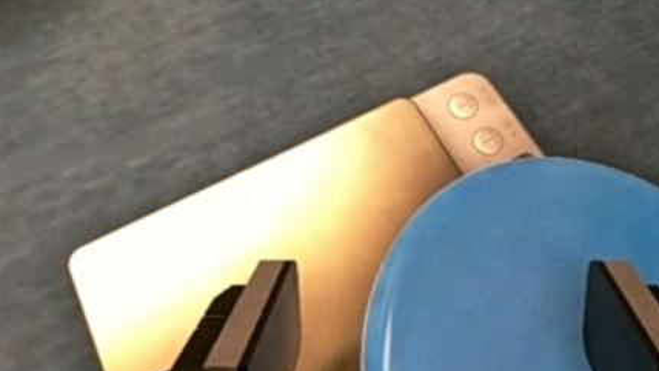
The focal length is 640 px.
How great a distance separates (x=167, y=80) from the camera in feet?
0.694

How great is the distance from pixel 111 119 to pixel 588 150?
14.7cm

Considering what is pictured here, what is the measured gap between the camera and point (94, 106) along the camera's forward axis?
210 millimetres

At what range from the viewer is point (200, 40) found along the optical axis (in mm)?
217

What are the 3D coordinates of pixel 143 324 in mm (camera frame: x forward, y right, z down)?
(160, -42, 32)

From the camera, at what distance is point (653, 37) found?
20.2cm

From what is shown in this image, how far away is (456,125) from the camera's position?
0.183 m

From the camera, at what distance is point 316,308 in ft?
0.517

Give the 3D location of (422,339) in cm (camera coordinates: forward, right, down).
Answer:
(13.0, 2.0, 3.1)

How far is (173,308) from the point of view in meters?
0.161

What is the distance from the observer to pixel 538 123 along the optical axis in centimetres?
19.3

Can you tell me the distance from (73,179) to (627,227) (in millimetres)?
155

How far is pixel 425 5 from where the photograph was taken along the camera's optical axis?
0.707 ft

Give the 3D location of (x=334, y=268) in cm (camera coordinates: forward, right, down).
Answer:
(16.1, 0.3, 2.0)

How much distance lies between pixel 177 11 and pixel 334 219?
0.103 meters
